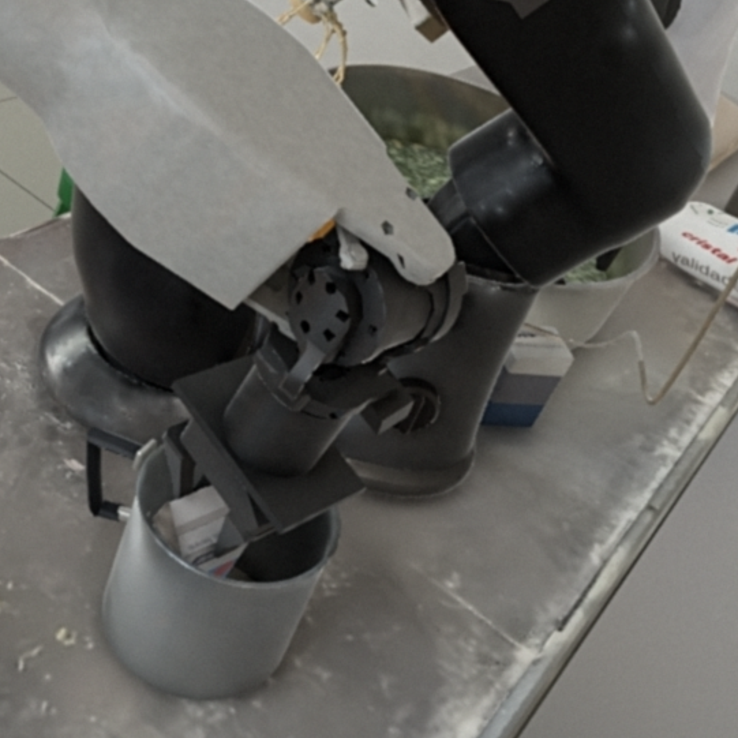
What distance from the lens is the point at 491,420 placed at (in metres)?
1.000

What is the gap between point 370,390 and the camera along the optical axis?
1.903 ft

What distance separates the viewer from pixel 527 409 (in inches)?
39.46

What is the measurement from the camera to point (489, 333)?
0.826 meters

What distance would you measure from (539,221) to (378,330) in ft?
0.961

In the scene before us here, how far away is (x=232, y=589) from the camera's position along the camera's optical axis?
62.9 cm

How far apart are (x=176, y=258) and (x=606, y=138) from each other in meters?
0.331

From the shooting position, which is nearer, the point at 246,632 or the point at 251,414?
the point at 251,414

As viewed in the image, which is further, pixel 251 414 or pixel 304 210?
pixel 251 414

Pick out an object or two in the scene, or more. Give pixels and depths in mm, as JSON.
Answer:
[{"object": "metal mug", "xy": [143, 603], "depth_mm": 659}]

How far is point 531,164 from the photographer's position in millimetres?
757

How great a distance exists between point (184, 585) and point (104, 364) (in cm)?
24.8

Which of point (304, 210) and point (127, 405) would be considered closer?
point (304, 210)

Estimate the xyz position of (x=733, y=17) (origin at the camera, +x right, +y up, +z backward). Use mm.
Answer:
(413, 399, -1279)

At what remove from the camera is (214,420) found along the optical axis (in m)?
0.607

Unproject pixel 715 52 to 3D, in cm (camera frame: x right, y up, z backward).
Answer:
(40.2, 36.7, -130.9)

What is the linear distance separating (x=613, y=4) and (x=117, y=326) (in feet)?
1.269

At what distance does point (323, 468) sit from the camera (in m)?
0.622
